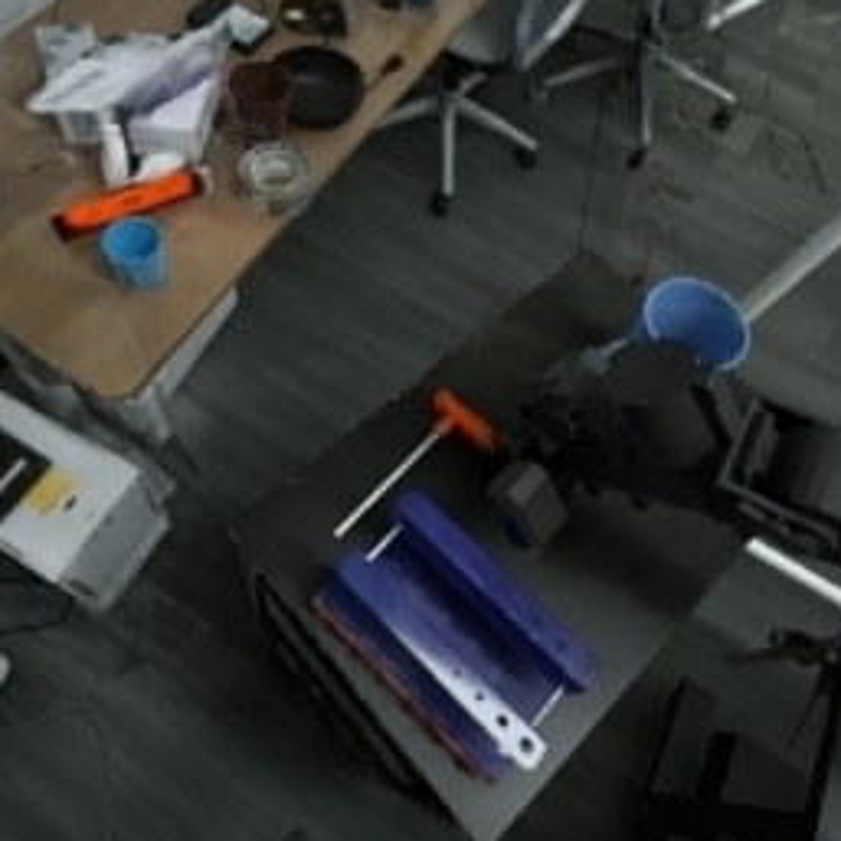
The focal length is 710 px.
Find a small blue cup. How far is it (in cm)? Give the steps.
Pixel: (125, 243)
Edge pixels: (132, 215), (132, 291)
Size in the image = 291 - 215 = 76 px
Real size: about 10.3 cm
Depth = focal length * real size / size in the image = 710 * 10.3 / 76 = 96.2 cm
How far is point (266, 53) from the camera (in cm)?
125.3
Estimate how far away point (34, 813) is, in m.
1.303
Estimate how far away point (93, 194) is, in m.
1.075
